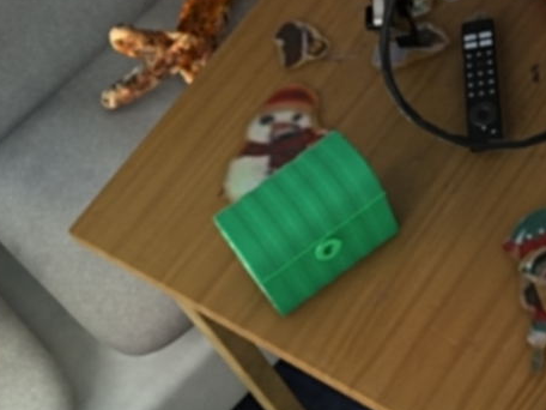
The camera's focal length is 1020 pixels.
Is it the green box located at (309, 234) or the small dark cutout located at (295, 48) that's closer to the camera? the green box
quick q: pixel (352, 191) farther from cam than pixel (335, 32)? no
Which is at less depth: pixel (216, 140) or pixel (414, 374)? pixel (414, 374)
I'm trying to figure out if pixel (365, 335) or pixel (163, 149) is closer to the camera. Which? pixel (365, 335)
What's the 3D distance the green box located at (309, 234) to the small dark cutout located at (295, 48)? 297 mm
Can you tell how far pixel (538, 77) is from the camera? 934 mm
